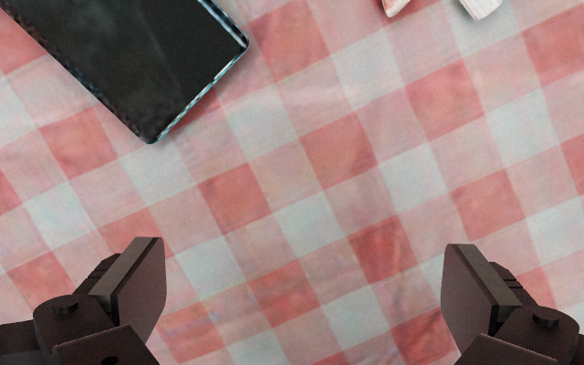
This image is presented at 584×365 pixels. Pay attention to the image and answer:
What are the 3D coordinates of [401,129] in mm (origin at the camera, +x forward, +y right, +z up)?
(272, 56, 28)

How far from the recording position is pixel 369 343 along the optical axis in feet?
1.006

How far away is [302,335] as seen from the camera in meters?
0.306

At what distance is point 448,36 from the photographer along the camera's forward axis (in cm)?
25.9

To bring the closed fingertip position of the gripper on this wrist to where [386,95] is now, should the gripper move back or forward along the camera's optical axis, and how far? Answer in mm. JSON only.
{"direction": "forward", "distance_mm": 113}

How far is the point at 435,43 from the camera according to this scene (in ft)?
0.852

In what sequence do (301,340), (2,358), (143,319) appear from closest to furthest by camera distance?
(2,358) → (143,319) → (301,340)

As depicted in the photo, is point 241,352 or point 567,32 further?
point 241,352

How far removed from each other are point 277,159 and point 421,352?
5.59 inches

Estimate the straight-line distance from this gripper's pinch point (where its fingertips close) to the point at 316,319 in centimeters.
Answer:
15.9

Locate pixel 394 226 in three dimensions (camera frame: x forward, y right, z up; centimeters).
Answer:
(28.6, 5.6, -2.4)

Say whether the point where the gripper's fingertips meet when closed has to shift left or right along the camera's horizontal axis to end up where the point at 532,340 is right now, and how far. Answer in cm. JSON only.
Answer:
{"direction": "right", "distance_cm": 4.1}

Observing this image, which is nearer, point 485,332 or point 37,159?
point 485,332

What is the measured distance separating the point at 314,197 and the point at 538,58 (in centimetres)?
13.2

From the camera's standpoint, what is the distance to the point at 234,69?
266 mm

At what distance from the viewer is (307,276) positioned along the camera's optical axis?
296 millimetres

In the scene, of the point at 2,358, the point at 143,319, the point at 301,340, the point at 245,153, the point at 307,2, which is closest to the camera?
the point at 2,358

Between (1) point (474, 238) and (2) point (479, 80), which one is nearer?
(2) point (479, 80)

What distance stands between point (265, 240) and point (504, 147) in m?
0.136

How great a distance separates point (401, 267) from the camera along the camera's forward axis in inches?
11.53

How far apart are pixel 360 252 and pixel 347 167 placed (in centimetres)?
4.9

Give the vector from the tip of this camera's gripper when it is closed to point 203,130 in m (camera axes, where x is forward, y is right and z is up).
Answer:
(0.120, -0.050, 0.052)

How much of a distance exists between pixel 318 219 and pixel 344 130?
5.1 cm

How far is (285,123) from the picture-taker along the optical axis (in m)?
0.272

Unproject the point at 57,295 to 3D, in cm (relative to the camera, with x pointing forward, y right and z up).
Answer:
(30.3, -13.4, -6.5)

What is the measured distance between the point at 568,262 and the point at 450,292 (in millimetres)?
184

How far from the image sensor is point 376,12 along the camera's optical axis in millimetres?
256
